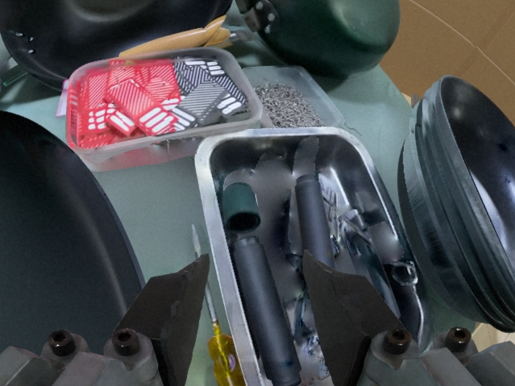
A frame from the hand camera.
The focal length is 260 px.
remaining end effector advance to the wok at (434, 268)? Round it. Tell me briefly.

Something like 8 centimeters.

State the distance between the gripper fingertips and the clear box at (303, 79). Round it. Tell me briefly.

Estimated at 31 centimeters.

With depth held fixed, what translation aligns the gripper with the wok at (434, 268)? Round it. Tell me briefly.

Just 17 centimeters right and 6 centimeters down.

